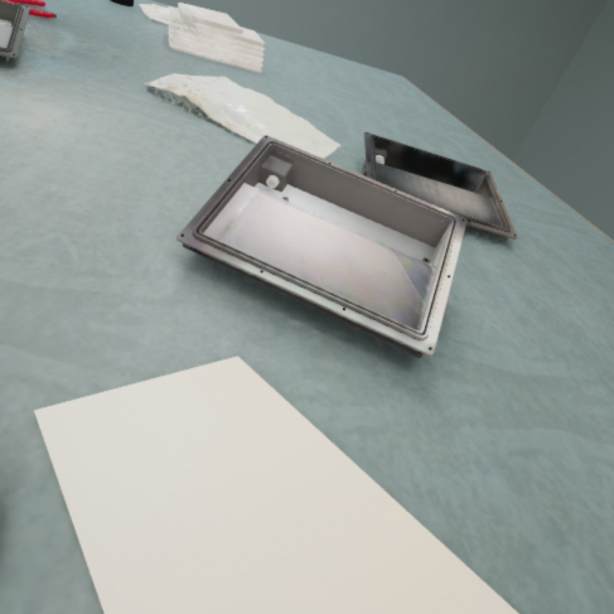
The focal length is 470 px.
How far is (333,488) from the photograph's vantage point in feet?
0.932

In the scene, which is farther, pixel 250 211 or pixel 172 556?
pixel 250 211

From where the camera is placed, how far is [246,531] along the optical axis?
0.816 feet

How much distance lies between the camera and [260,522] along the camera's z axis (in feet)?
0.835

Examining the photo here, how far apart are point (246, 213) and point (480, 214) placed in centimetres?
40.5

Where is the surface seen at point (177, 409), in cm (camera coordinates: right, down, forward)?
(-7.9, 6.2, 29.0)

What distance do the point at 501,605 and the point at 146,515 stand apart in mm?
192

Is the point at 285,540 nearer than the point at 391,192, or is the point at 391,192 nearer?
the point at 285,540

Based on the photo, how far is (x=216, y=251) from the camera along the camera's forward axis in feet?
1.222

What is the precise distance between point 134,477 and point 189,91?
0.624m

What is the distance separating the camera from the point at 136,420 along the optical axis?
0.903 ft

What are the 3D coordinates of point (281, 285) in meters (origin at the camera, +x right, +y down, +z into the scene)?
(-0.020, -0.017, 0.367)

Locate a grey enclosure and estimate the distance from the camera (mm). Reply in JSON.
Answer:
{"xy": [400, 269], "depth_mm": 410}

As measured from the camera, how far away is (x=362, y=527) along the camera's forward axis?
0.272 meters

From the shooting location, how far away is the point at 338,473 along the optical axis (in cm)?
29.3

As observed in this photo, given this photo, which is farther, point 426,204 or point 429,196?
point 429,196

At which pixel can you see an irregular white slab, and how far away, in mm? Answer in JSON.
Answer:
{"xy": [232, 111], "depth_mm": 689}

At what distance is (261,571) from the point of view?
0.776 feet

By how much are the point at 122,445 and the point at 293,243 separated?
0.690 feet
